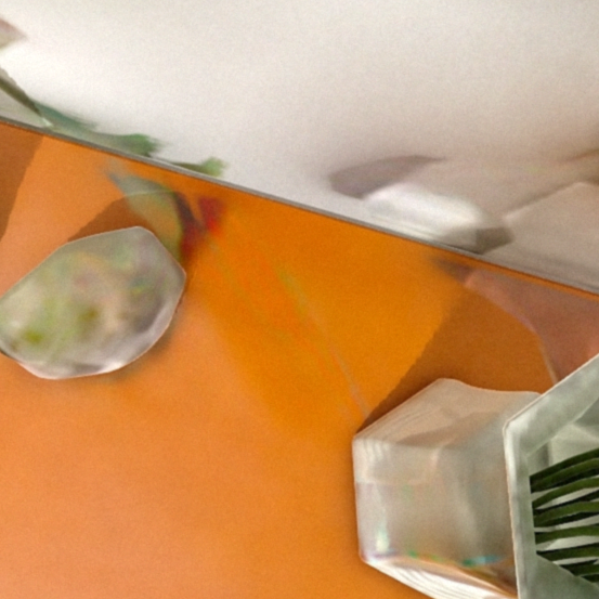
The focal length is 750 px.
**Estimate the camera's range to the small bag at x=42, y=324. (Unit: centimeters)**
31.4

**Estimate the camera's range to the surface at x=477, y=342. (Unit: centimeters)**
40.8

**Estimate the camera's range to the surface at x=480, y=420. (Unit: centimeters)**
30.0

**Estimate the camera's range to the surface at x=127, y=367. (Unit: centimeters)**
37.1

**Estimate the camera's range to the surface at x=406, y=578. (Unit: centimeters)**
35.7

